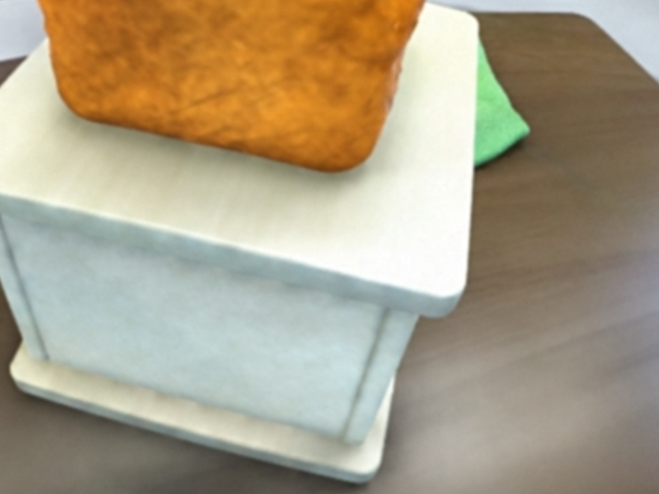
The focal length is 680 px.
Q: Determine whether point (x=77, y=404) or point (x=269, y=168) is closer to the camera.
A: Point (x=269, y=168)
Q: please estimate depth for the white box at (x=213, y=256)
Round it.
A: 16 cm
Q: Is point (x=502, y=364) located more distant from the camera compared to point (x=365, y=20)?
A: Yep
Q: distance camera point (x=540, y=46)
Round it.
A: 48 cm
